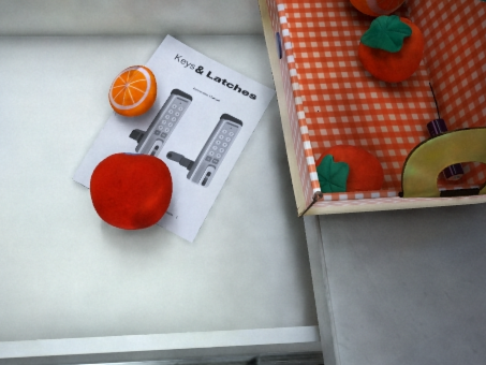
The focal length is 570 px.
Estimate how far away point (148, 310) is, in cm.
56.7
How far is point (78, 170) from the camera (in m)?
0.61
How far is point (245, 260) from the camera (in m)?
0.59
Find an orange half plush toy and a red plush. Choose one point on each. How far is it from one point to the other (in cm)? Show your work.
Orange half plush toy: at (136, 95), depth ≈ 60.3 cm
Red plush: at (393, 54), depth ≈ 45.6 cm
Gap in the image plane ≈ 21.6 cm
Depth gap = 60.3 − 45.6 = 14.7 cm
Distance = √(gap in the image plane² + depth gap²) = √(21.6² + 14.7²) = 26.1 cm
